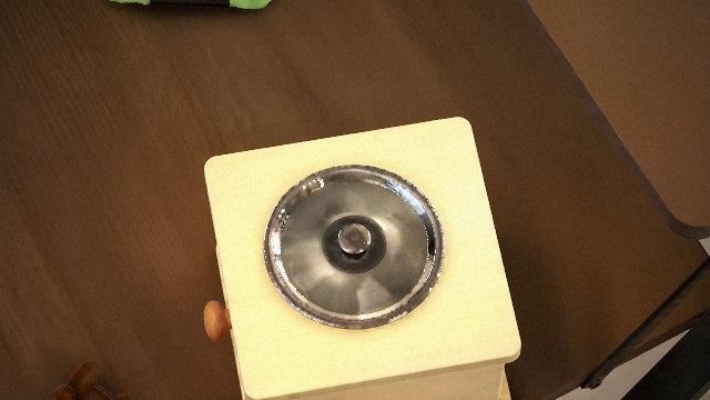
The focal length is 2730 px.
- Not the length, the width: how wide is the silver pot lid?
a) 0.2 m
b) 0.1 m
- b
